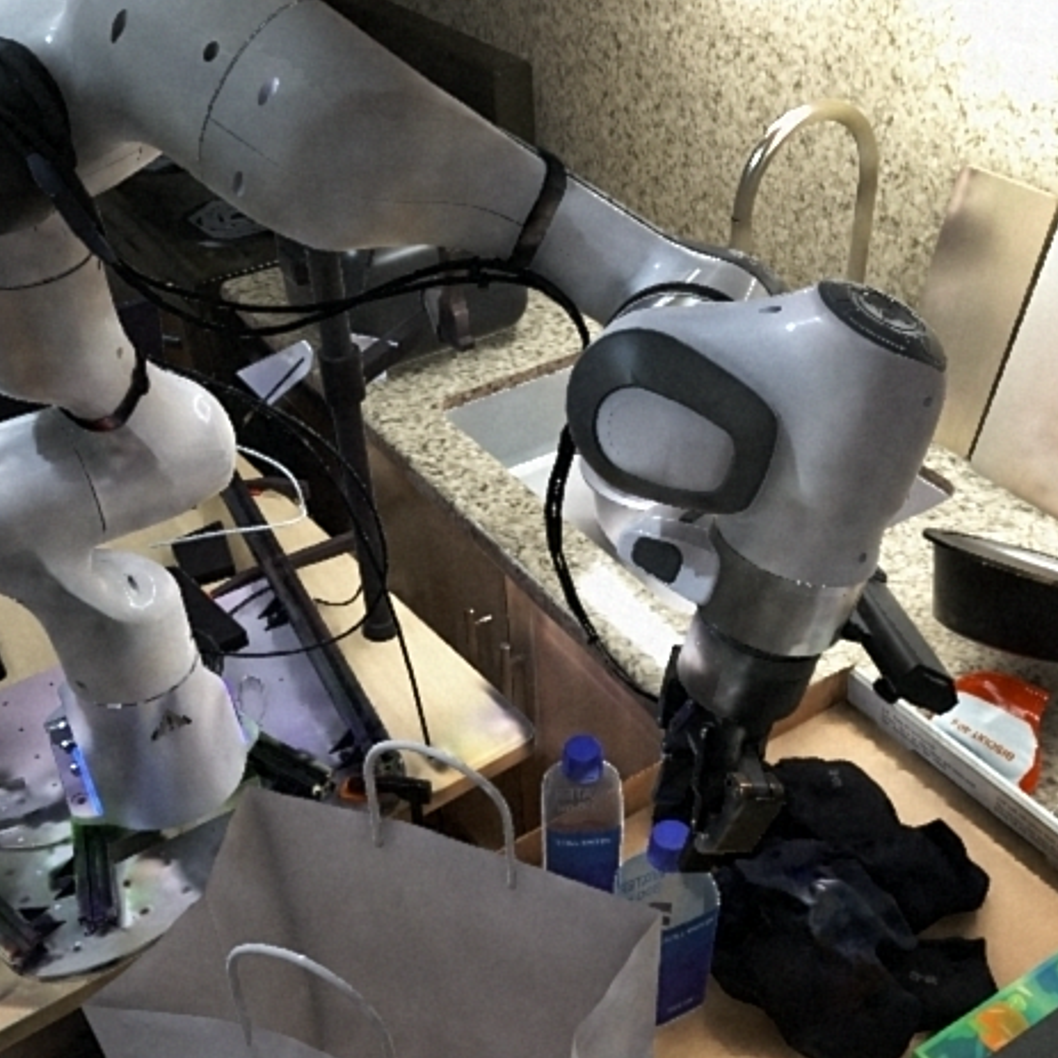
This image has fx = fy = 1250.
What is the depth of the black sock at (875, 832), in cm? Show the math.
Physical span ≈ 18.3 cm
Endpoints: (792, 767), (975, 911)
Apparent span = sqrt((975 - 792)^2 + (911 - 767)^2) = 233 px
Distance = focal length * physical span / apparent span = 1250 * 18.3 / 233 = 98.2 cm
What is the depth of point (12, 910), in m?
1.08
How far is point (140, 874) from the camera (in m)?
1.14
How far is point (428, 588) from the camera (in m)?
1.74
